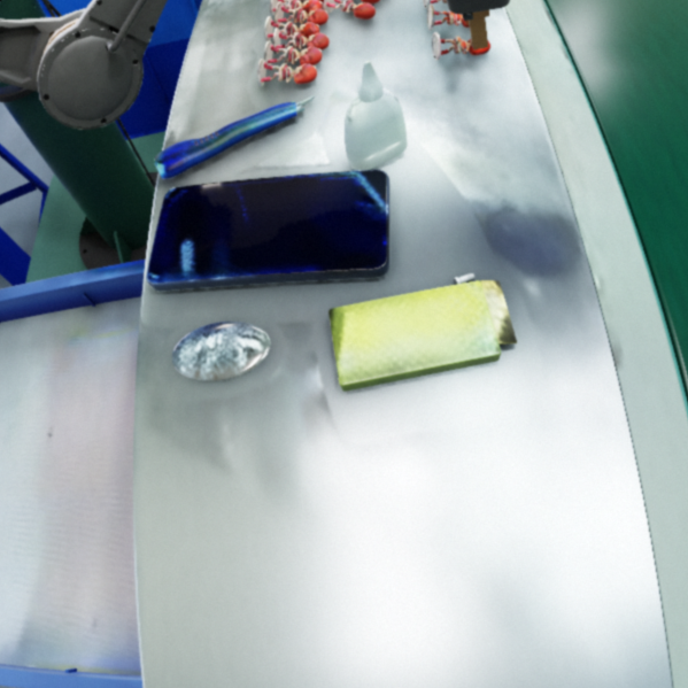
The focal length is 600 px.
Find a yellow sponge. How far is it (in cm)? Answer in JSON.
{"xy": [396, 354], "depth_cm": 36.4}
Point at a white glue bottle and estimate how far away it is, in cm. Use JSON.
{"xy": [371, 145], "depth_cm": 40.4}
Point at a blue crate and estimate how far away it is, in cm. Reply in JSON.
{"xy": [111, 280], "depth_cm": 60.0}
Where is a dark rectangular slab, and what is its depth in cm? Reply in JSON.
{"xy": [214, 250], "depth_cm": 39.4}
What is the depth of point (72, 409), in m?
0.592
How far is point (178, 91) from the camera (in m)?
0.473
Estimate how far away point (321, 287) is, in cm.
39.5
